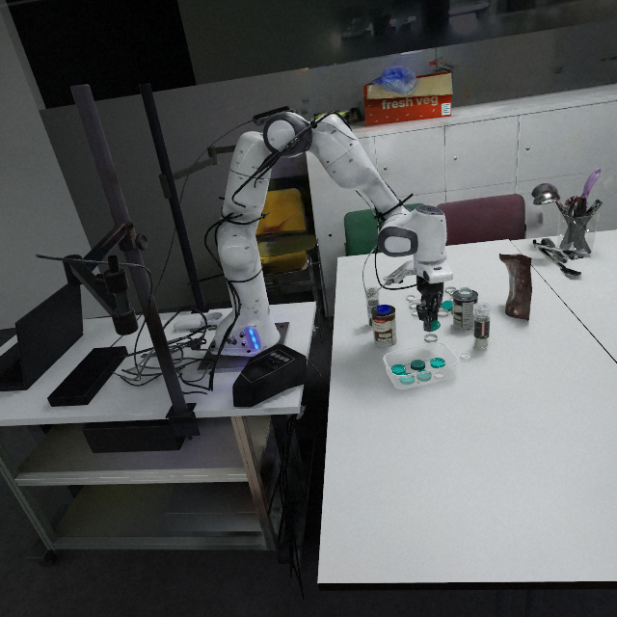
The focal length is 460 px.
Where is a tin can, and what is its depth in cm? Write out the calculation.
Position in the image: (383, 329)
Edges: (372, 327), (396, 325)
Size in pixels = sqrt((396 - 372)^2 + (327 - 325)^2) = 24 px
Real size: about 7.2 cm
Depth = focal length * real size / size in pixels = 460 * 7.2 / 24 = 138.0 cm
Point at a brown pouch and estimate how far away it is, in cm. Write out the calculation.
Position in the image: (517, 293)
Edges: (515, 253), (515, 317)
Size in pixels = 317 - 253 = 64 px
Real size: about 20.1 cm
Depth = focal length * real size / size in pixels = 460 * 20.1 / 64 = 144.5 cm
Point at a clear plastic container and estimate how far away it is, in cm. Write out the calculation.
Position in the image: (402, 380)
Edges: (386, 373), (456, 356)
Size in pixels = sqrt((456 - 386)^2 + (373 - 356)^2) = 72 px
Real size: about 19.4 cm
Depth = focal length * real size / size in pixels = 460 * 19.4 / 72 = 123.9 cm
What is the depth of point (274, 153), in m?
1.076
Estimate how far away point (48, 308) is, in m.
1.471
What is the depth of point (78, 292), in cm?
163.8
